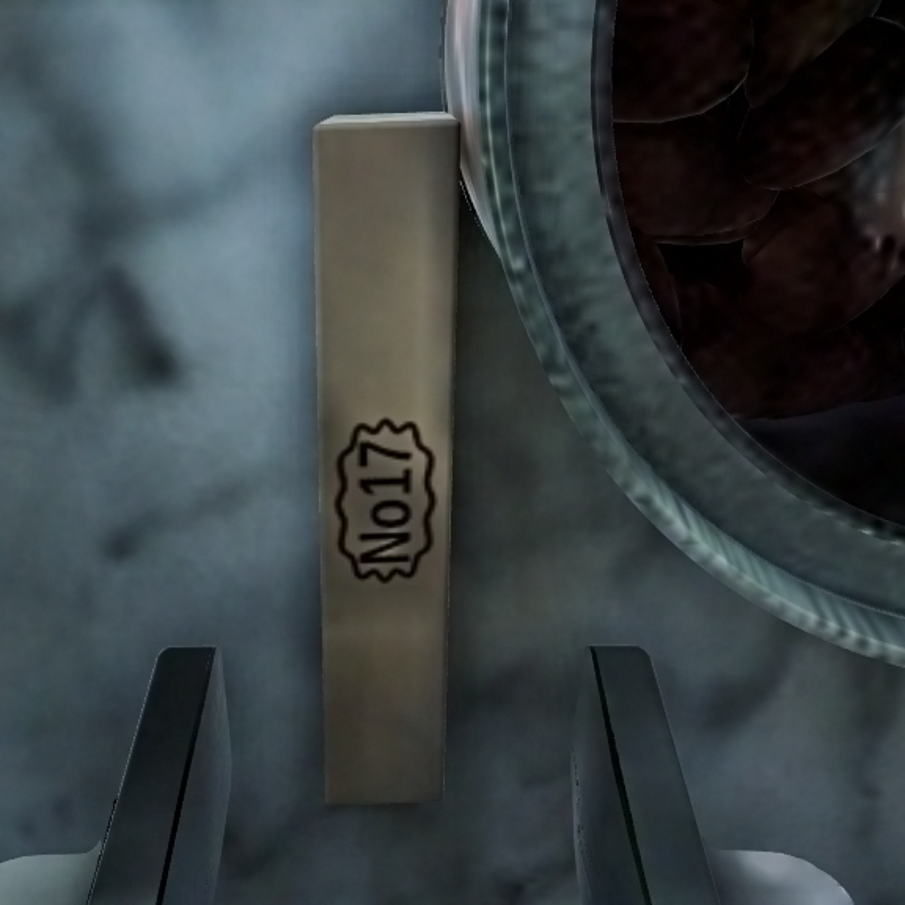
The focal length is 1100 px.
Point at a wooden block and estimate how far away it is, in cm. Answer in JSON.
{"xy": [403, 703], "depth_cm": 12.2}
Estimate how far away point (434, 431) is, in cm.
11.1
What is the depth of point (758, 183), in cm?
11.3
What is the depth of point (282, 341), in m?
0.134
